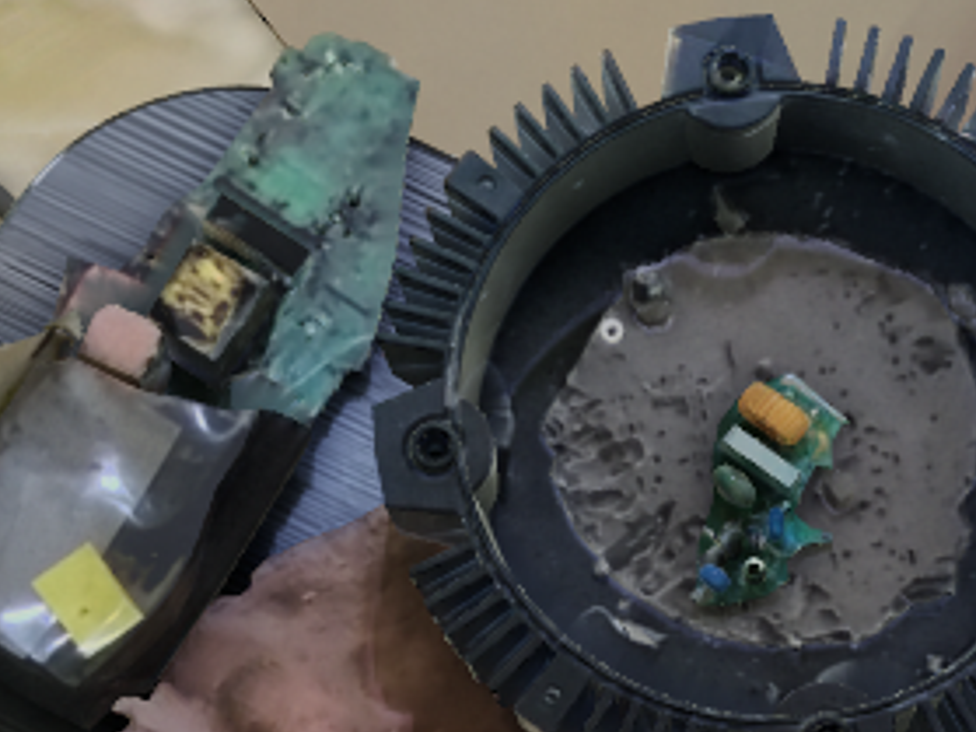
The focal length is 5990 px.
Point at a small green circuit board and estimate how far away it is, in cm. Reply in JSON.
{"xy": [753, 502], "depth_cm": 138.0}
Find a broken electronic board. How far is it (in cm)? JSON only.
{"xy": [190, 439], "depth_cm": 139.1}
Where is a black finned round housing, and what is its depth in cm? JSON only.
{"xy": [634, 344], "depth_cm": 139.2}
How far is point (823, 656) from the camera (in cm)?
137.8
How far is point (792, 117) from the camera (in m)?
1.385
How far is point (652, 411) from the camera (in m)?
1.388
